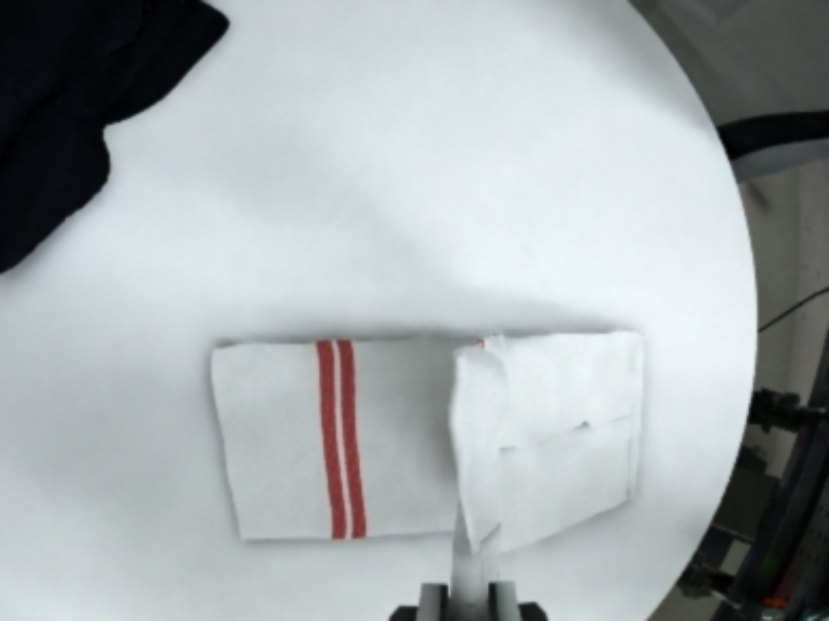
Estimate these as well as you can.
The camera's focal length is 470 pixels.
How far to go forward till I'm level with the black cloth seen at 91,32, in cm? 11 cm
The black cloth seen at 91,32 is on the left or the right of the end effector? left
